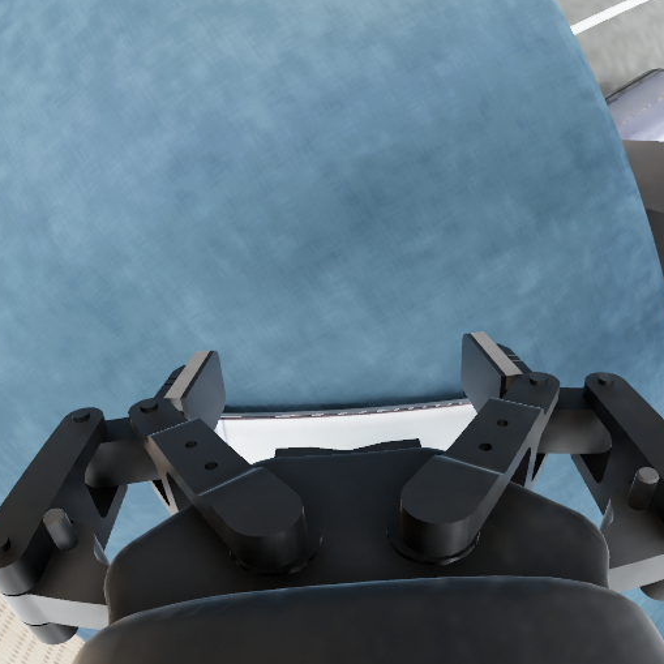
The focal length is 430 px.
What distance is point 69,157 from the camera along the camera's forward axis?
0.618 feet

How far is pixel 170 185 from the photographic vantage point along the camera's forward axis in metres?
0.197

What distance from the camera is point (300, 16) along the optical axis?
16.5 cm

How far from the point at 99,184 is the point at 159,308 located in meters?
0.075

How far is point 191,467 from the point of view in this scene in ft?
0.245

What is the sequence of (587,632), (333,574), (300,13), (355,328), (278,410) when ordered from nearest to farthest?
(587,632)
(333,574)
(300,13)
(355,328)
(278,410)

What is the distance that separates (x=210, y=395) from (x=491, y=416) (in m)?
0.088

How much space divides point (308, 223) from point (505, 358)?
122 millimetres

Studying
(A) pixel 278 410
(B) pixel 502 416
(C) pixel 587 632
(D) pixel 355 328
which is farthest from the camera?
(A) pixel 278 410

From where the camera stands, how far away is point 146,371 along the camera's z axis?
0.239 meters

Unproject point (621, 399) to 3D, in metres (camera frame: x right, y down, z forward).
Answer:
(0.070, 0.019, 0.088)

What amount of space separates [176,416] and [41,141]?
19.2cm

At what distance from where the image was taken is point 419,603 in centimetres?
2.7

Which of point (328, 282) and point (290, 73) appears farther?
point (328, 282)

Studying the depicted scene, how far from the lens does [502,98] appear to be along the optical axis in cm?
18.1

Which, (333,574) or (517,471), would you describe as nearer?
(333,574)

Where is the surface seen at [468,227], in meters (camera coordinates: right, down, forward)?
(0.070, -0.052, 0.208)

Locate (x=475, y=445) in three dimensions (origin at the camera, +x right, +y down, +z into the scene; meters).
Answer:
(0.026, 0.021, 0.075)

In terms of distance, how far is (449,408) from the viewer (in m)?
0.235

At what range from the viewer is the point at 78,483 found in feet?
0.268

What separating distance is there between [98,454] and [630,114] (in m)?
0.791

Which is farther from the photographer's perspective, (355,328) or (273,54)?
(355,328)

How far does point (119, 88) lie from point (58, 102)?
4.0cm
